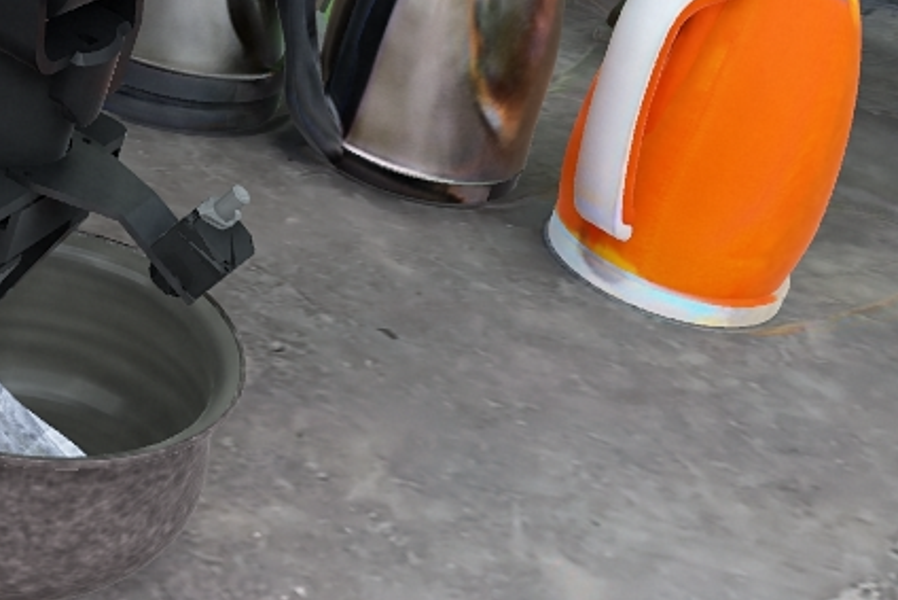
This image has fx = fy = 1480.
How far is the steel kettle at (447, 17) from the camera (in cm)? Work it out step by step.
Real size ≈ 18.3 cm
Edges: (275, 2), (560, 28)
Size in the image = √((560 - 275)² + (28 - 2)²) = 286 px
Distance from the camera = focal length × real size / size in the image = 1480 × 18.3 / 286 = 94.7 cm
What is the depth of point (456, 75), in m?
0.913
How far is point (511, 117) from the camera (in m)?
0.945
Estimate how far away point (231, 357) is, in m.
0.589
